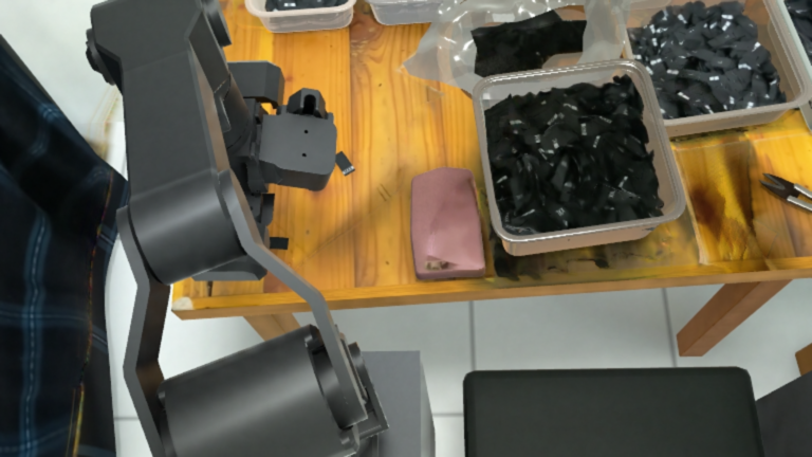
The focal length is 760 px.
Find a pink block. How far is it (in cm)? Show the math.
Position in the image: (440, 204)
Endpoints: (438, 168), (450, 277)
Apparent size = sqrt((450 - 438)**2 + (277 - 168)**2) = 110 px
Real size ~ 10.9 cm
Depth = focal length * real size / apparent size = 760 * 10.9 / 110 = 75.3 cm
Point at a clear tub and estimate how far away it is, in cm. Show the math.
Position in the image: (568, 75)
Endpoints: (483, 170), (669, 140)
Apparent size = sqrt((669 - 483)**2 + (170 - 140)**2) = 188 px
Real size ~ 16.8 cm
Depth = focal length * real size / apparent size = 760 * 16.8 / 188 = 67.9 cm
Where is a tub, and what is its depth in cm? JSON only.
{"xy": [299, 23], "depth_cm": 82.4}
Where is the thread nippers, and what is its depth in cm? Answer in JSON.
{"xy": [783, 192], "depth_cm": 72.4}
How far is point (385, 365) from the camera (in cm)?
69.0
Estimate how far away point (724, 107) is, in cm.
75.9
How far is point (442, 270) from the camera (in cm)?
70.2
